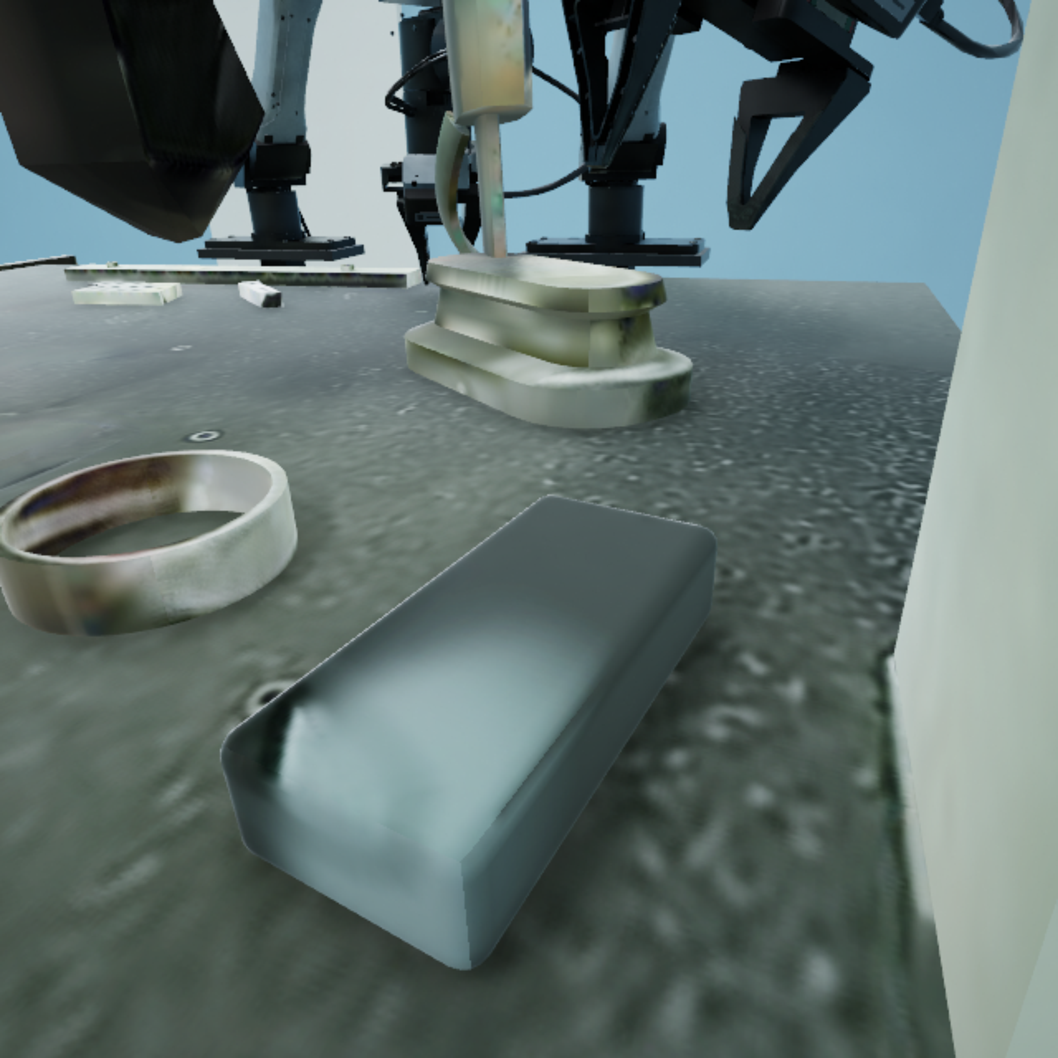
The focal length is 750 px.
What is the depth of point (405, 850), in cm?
10.7
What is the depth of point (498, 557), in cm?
17.8
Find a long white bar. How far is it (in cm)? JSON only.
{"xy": [266, 276], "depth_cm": 77.8}
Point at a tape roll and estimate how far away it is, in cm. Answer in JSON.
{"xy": [185, 590], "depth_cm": 20.5}
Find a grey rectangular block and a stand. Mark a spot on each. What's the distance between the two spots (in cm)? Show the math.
Grey rectangular block: pixel (559, 640), depth ≈ 14.7 cm
Stand: pixel (483, 334), depth ≈ 40.7 cm
Difference in the image plane ≈ 13.2 cm
Depth difference = 40.7 - 14.7 = 26.0 cm
Straight-line distance = √(difference in the image plane² + depth difference²) = √(13.2² + 26.0²) = 29.2 cm
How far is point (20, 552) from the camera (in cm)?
20.0
